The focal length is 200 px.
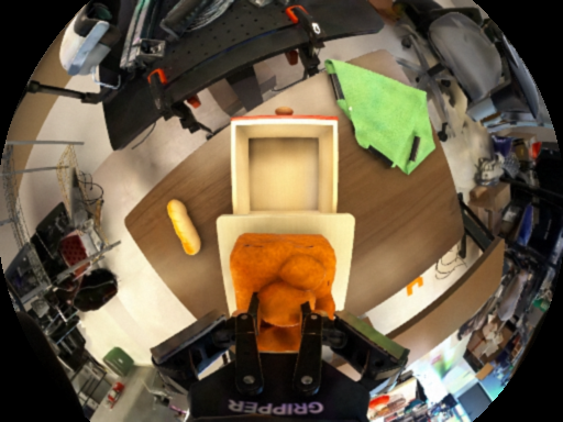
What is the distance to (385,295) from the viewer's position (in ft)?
1.139

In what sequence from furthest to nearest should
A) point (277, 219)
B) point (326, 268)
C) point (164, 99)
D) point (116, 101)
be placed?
point (116, 101)
point (164, 99)
point (277, 219)
point (326, 268)

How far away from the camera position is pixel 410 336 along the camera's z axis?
22.3cm

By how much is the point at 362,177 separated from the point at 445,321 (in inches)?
12.11

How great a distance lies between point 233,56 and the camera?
9.66 inches

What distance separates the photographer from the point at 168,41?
0.222 m

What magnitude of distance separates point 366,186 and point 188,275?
36.1 cm

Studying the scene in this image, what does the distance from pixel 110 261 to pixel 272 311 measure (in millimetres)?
1723

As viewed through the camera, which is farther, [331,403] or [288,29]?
[288,29]

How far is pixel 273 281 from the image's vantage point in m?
0.153

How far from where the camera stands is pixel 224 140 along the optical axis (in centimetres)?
28.6

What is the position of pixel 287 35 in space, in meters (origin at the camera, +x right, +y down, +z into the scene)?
(0.010, -0.294, 0.236)

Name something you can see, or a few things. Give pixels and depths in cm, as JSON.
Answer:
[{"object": "bread roll", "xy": [189, 234], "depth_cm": 29.7}, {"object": "grey office chair", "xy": [476, 107], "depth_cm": 40.4}, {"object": "green towel", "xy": [397, 137], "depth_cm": 27.1}]

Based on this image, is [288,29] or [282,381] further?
[288,29]

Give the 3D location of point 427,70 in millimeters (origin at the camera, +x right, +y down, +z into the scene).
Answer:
(821, -790, 684)

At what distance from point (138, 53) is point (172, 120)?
0.877m

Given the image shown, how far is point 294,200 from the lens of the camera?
290mm

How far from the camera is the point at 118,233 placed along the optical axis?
107.5cm
